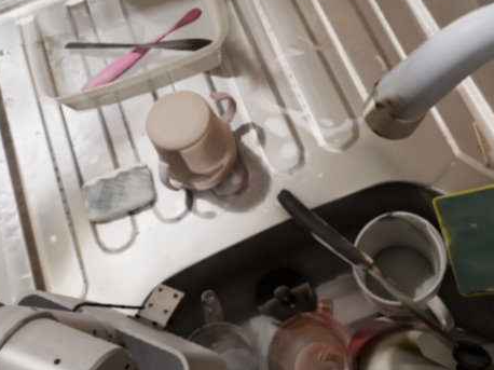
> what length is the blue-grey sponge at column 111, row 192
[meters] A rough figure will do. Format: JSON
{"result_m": 0.07}
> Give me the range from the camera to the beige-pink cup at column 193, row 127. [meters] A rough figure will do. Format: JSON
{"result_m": 0.68}
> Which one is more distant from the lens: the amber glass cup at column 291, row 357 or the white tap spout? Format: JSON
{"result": "amber glass cup"}
